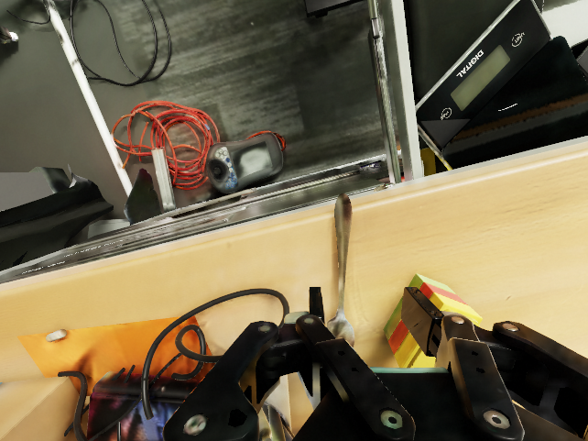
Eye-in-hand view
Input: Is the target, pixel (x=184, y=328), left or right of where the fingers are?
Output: left
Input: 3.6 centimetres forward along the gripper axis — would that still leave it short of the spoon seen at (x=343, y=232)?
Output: yes
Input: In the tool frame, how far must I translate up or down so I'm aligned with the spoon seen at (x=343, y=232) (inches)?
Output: up: 0.9
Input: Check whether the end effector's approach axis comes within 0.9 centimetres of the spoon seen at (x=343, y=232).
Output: no
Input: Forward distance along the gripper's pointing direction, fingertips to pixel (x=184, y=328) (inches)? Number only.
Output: 2.9
